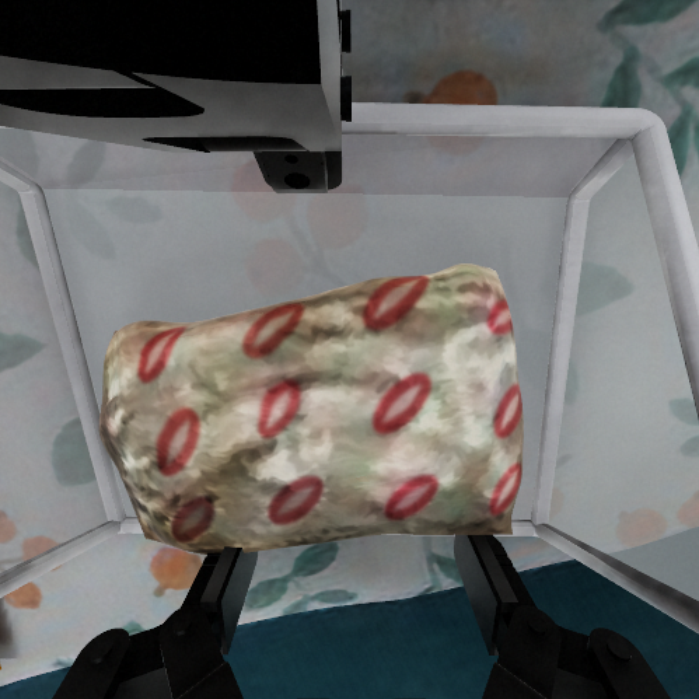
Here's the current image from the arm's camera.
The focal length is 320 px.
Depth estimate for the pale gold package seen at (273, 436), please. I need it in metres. ~0.104 m
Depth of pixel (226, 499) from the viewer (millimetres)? ~109 mm
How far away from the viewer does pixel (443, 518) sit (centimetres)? ~11.4 cm
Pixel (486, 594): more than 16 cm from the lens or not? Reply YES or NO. NO
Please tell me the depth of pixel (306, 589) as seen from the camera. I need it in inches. ~6.3 in
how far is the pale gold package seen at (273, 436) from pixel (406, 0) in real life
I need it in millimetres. ~146 mm
